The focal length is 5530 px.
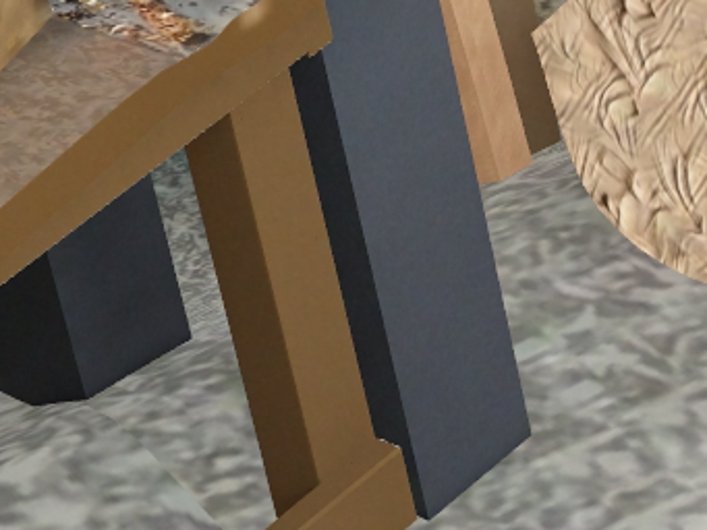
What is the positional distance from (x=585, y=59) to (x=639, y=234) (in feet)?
0.573

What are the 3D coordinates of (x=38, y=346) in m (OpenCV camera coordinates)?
(-0.300, 0.078, 5.271)

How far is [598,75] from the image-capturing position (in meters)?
5.212

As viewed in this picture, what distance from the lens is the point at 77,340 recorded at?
205.81 inches

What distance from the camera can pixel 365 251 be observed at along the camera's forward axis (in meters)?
4.769

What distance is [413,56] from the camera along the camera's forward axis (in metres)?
4.732

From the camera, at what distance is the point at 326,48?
15.242 feet

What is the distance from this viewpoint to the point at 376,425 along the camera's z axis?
4918mm

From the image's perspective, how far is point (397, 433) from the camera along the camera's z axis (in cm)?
490.1

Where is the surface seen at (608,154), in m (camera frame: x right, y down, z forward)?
(0.241, -0.105, 5.221)

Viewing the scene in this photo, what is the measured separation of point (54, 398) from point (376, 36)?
76.0 cm

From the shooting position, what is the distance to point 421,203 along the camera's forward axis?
4.801 meters

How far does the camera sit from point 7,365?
210.03 inches

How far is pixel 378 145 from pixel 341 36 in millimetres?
125

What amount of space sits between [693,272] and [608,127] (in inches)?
6.58

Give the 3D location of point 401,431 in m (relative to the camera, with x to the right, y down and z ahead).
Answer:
(0.042, 0.148, 4.894)

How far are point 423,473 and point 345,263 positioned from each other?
23.0 cm
